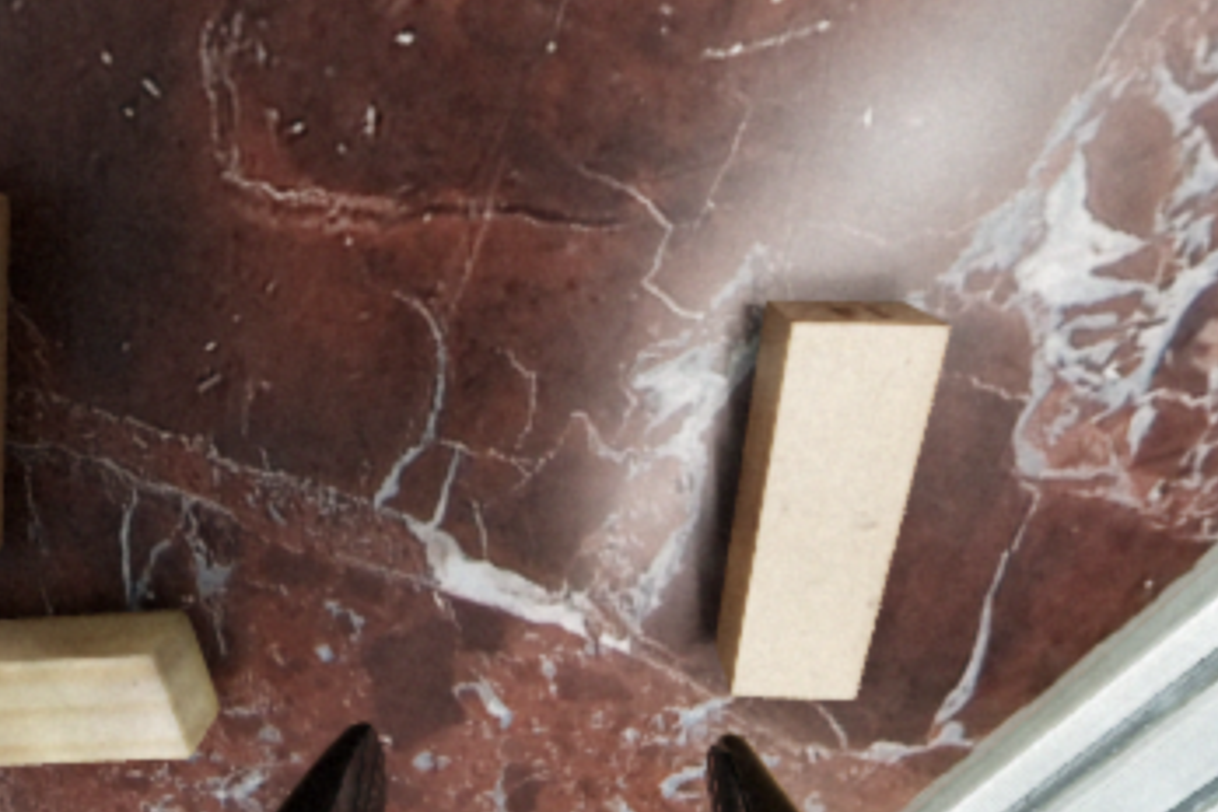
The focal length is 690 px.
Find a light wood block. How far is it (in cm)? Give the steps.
Pixel: (68, 677)
Opposite edges: (44, 616), (53, 762)
Size in pixels = √((53 - 44)² + (762 - 616)²) = 146 px
Physical size ≈ 3.1 cm
Distance = focal length × physical size / size in pixels = 690 × 3.1 / 146 = 14.7 cm
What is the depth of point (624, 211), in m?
0.113
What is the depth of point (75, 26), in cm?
10.6
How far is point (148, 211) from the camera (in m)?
0.117
